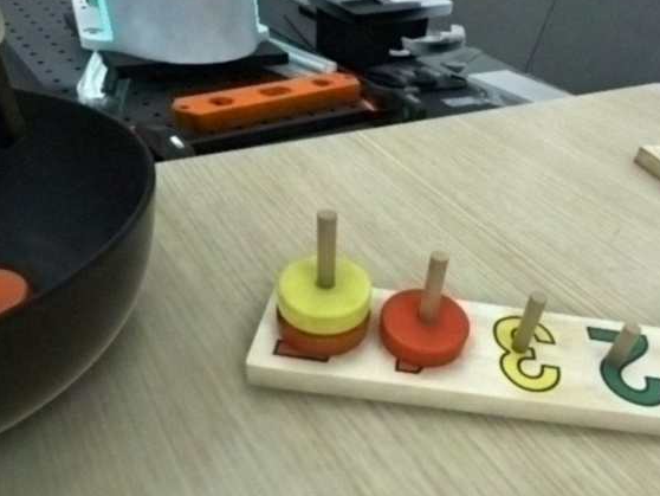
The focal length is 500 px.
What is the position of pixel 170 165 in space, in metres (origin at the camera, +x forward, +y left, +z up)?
(0.330, 0.093, 0.048)

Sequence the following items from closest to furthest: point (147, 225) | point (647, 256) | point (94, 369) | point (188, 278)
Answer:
point (147, 225)
point (94, 369)
point (188, 278)
point (647, 256)

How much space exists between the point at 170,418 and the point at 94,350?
0.04 m

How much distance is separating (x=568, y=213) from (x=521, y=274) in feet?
0.28

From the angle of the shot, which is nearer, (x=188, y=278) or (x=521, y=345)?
(x=521, y=345)

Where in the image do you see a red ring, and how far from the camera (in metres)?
(406,333), 0.189 metres

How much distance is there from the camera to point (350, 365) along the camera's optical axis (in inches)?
7.44

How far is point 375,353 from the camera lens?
0.637 feet

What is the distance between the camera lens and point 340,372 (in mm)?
186

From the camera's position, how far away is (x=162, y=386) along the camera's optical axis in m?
0.20

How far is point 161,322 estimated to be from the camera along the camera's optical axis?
0.22 metres

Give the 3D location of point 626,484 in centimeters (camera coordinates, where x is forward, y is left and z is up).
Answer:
(16.1, -10.8, -8.7)

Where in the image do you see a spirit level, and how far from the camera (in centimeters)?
(345, 87), 53.6 centimeters

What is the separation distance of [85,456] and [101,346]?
36 mm

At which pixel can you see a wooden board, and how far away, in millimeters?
(635, 364), 192 millimeters

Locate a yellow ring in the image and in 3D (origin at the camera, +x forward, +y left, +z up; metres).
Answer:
(340, 308), at (0.183, -0.005, -0.023)

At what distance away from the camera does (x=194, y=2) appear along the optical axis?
492 mm

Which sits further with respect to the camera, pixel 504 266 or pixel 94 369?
pixel 504 266

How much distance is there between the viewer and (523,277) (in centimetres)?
25.7

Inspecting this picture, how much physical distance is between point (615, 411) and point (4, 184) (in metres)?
0.28

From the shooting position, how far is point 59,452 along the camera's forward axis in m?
0.17
